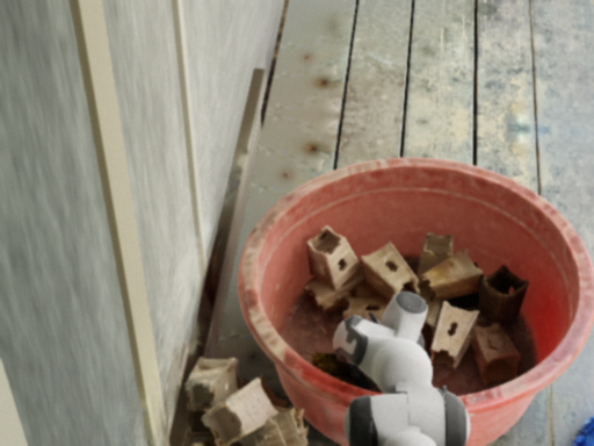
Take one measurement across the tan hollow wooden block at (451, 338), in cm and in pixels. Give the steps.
Real size ≈ 13.4 cm
Edges: (445, 364), (460, 309)
Apparent size = √((460 − 445)² + (364 − 309)²) = 57 px
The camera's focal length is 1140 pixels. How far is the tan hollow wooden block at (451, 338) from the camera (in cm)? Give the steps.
Depth = focal length × real size / apparent size = 1140 × 13.4 / 57 = 268.0 cm
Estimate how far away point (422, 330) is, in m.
2.734
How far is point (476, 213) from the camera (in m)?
2.753
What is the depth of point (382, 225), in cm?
283.4
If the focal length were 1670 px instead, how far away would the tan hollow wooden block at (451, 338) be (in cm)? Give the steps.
Depth = focal length × real size / apparent size = 1670 × 13.4 / 57 = 392.6 cm
